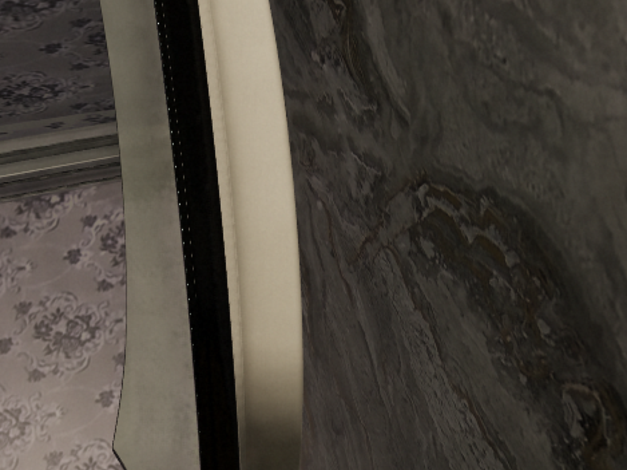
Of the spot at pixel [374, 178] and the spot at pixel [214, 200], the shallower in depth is the spot at pixel [214, 200].
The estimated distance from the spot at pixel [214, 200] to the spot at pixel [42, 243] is 59 cm.
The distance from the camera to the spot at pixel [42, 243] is 61 cm.
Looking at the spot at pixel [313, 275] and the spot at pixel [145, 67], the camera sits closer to the spot at pixel [145, 67].
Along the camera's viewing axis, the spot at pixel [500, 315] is 23 cm out.
